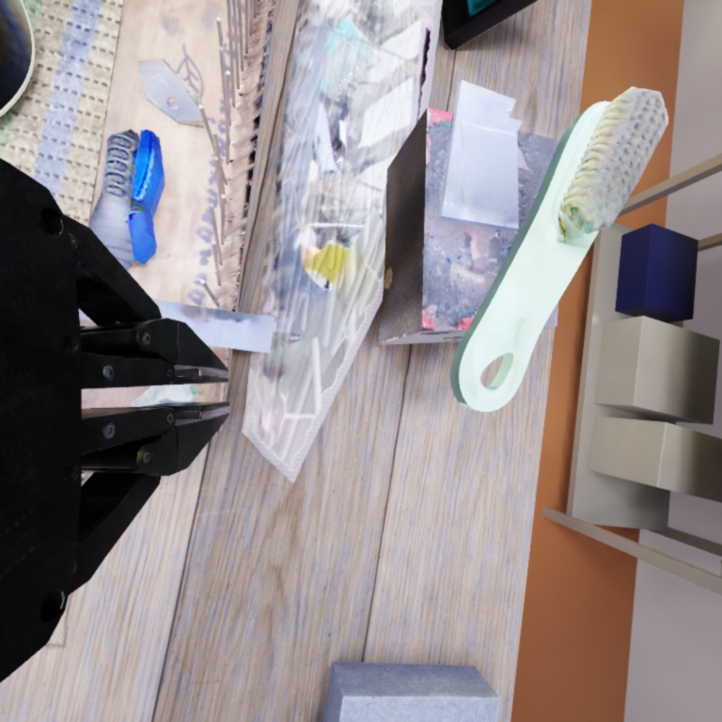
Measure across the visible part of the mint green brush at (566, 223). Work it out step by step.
True span ~ 17.5 cm
Edges: (471, 409), (636, 88)
Apparent span = sqrt((636 - 471)**2 + (409 - 88)**2) = 361 px
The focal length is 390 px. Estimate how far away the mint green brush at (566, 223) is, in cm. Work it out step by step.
Depth = focal length * true span / apparent span = 390 * 17.5 / 361 = 18.9 cm
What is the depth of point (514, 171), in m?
0.20
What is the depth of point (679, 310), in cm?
124.6
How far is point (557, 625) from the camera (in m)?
1.30
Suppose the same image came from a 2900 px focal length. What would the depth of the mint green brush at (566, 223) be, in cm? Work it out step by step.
Depth = focal length * true span / apparent span = 2900 * 17.5 / 361 = 140.6 cm
